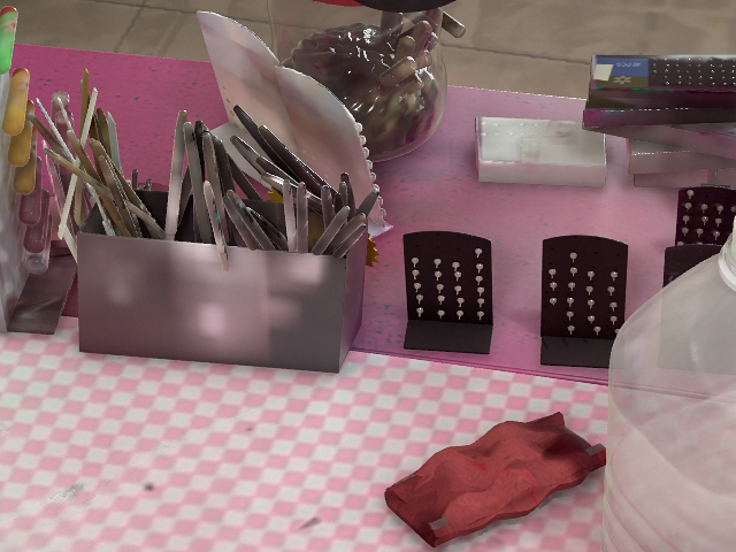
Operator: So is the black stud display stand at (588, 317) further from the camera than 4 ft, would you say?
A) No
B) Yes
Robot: B
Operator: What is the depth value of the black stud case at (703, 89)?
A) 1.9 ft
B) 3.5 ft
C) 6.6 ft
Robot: C
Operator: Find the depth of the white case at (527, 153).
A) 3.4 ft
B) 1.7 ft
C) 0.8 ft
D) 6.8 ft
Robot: D
